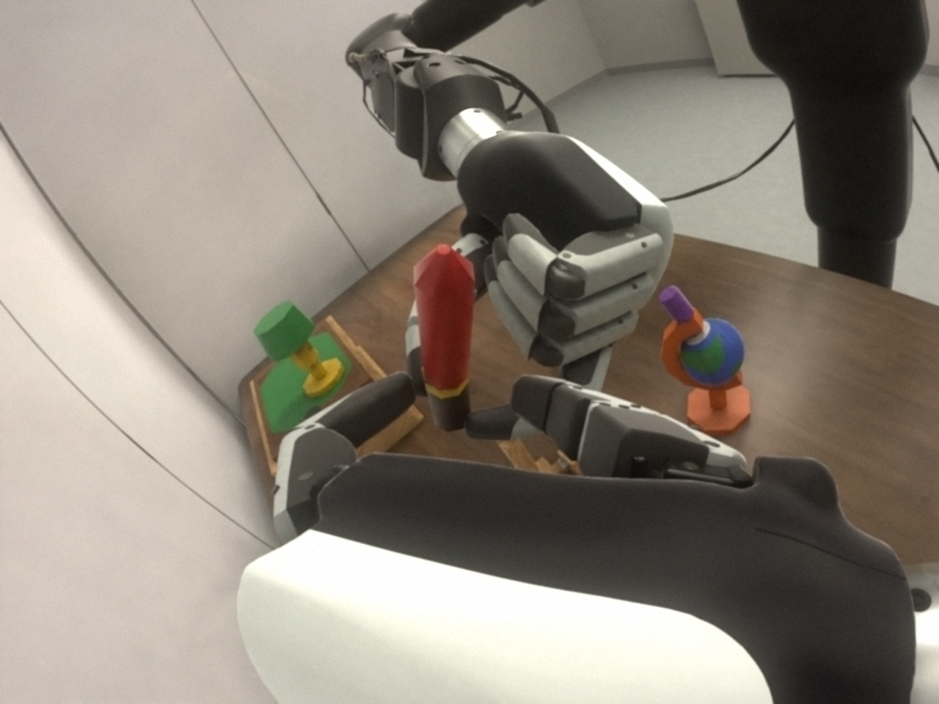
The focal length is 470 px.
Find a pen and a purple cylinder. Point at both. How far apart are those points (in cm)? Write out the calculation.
Pen: at (447, 323), depth ≈ 13.3 cm
Purple cylinder: at (681, 310), depth ≈ 27.8 cm
Gap across the image ≈ 14.4 cm
Depth gap = 27.8 − 13.3 = 14.5 cm
Distance = √(gap across the image² + depth gap²) = √(14.4² + 14.5²) = 20.4 cm
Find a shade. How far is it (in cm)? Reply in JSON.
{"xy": [295, 325], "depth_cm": 43.9}
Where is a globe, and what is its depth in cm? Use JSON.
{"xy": [722, 345], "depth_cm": 27.7}
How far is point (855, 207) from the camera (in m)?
0.394
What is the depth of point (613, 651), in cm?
4.3
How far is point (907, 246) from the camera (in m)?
1.125
